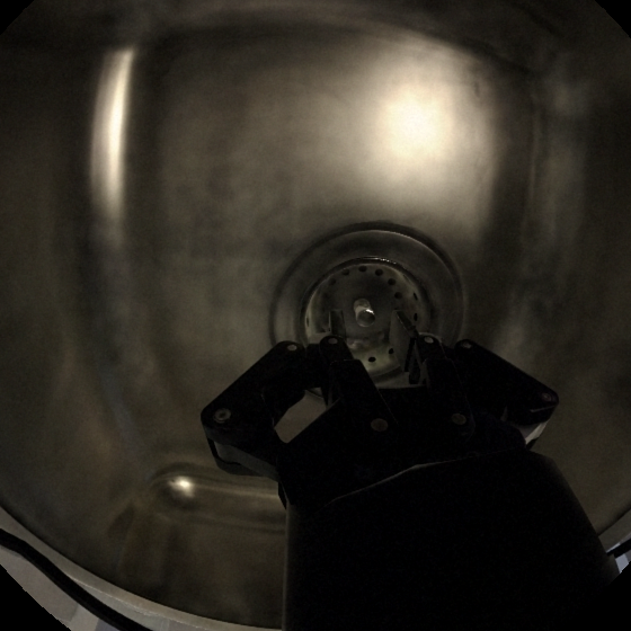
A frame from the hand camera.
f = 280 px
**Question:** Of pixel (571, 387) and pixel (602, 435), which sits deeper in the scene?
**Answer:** Of pixel (571, 387) and pixel (602, 435), the one farther from the camera is pixel (571, 387).

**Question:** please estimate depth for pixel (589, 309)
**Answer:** Along the camera's viewing axis, pixel (589, 309) is 10.4 centimetres out.

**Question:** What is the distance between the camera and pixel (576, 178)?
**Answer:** Pixel (576, 178) appears at a camera distance of 10.0 centimetres.

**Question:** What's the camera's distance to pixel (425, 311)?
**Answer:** Along the camera's viewing axis, pixel (425, 311) is 16.4 centimetres out.

